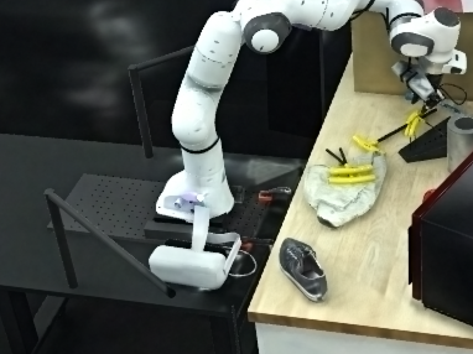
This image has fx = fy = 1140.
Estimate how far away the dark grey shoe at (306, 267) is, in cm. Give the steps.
Real span ≈ 8.5 cm
Endpoints: (292, 282), (315, 259)
Span in pixels = √((315 - 292)² + (282 - 259)²) = 33 px
Depth = focal length × real span / span in pixels = 1140 × 8.5 / 33 = 293.6 cm
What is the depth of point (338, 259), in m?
2.947
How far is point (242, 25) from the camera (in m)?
2.879
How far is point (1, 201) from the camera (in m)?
3.493
